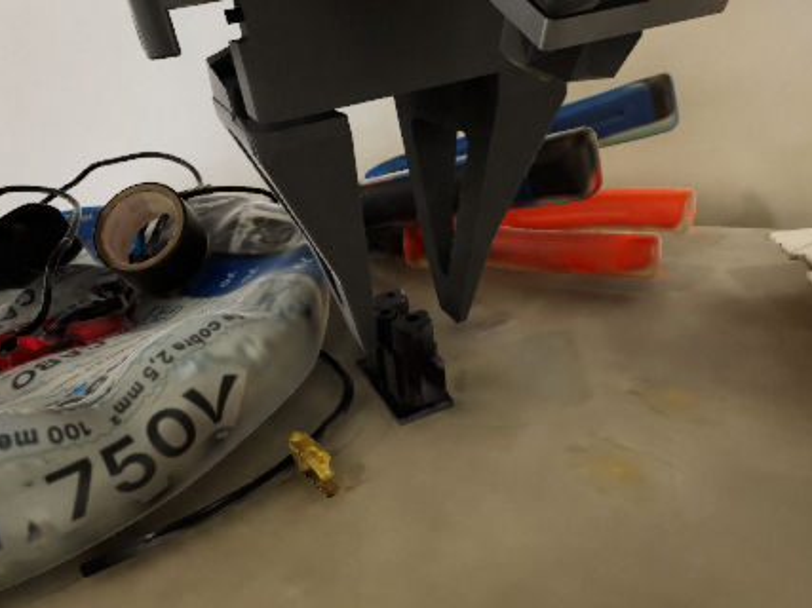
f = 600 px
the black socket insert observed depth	17.4 cm
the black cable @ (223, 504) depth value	15.3 cm
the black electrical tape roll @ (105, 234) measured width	4.5 cm
